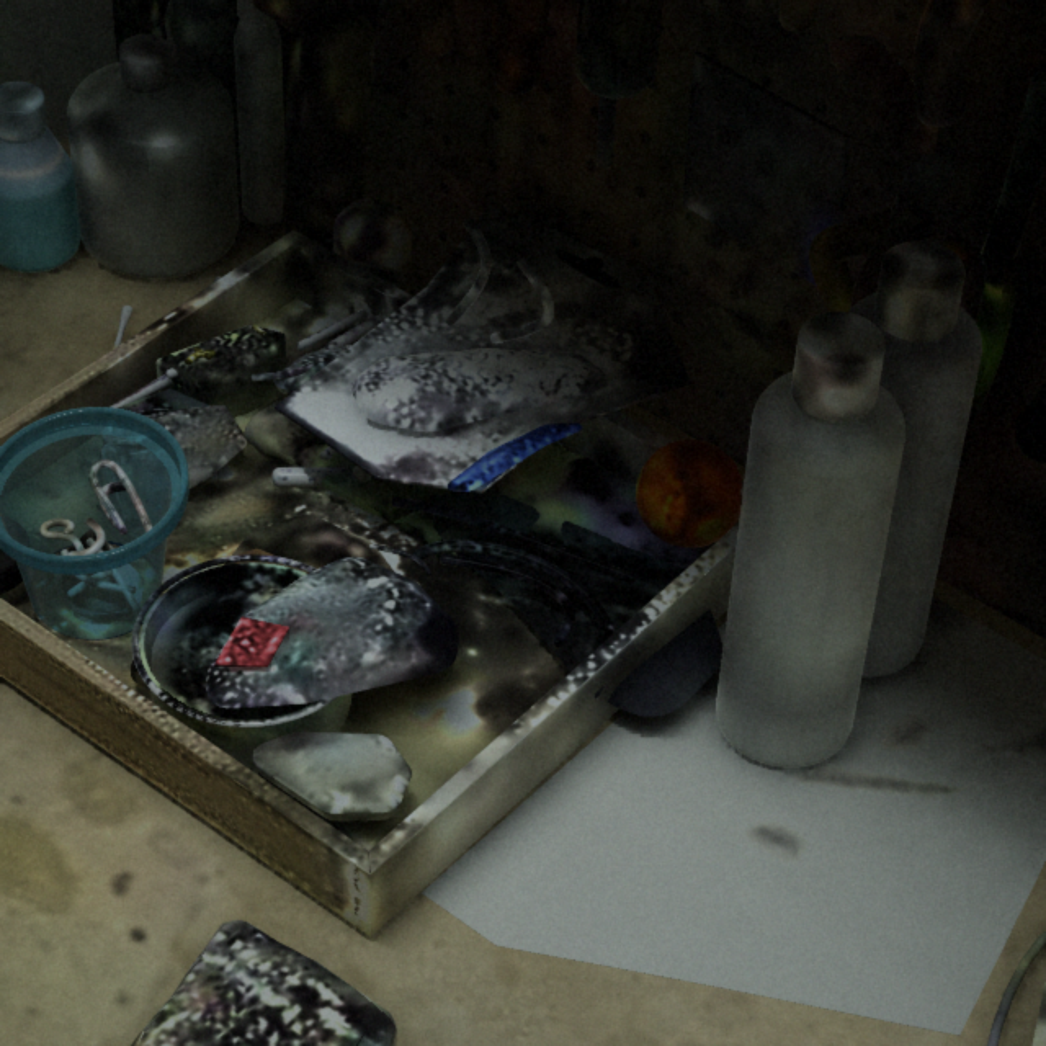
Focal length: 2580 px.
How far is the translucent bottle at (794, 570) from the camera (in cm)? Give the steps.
Physical size ≈ 5.0 cm
Endpoints: (733, 561), (879, 583)
Apparent size = √((879 − 733)² + (583 − 561)²) = 148 px
Distance from the camera = focal length × physical size ÷ apparent size = 2580 × 5.0 ÷ 148 = 87.2 cm
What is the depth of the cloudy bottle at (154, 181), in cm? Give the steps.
Physical size ≈ 10.5 cm
Endpoints: (145, 34), (160, 279)
Apparent size = √((160 − 145)² + (279 − 34)²) = 245 px
Distance from the camera = focal length × physical size ÷ apparent size = 2580 × 10.5 ÷ 245 = 110.6 cm
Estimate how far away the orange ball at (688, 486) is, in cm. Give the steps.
Physical size ≈ 4.1 cm
Endpoints: (688, 440), (688, 547)
Apparent size = 547 − 440 = 107 px
Distance from the camera = focal length × physical size ÷ apparent size = 2580 × 4.1 ÷ 107 = 98.9 cm
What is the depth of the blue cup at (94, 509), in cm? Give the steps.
Physical size ≈ 8.6 cm
Endpoints: (94, 407), (94, 640)
Apparent size = 640 − 407 = 233 px
Distance from the camera = focal length × physical size ÷ apparent size = 2580 × 8.6 ÷ 233 = 95.2 cm
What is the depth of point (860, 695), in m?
0.960
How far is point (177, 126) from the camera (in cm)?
107.3
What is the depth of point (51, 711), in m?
0.933
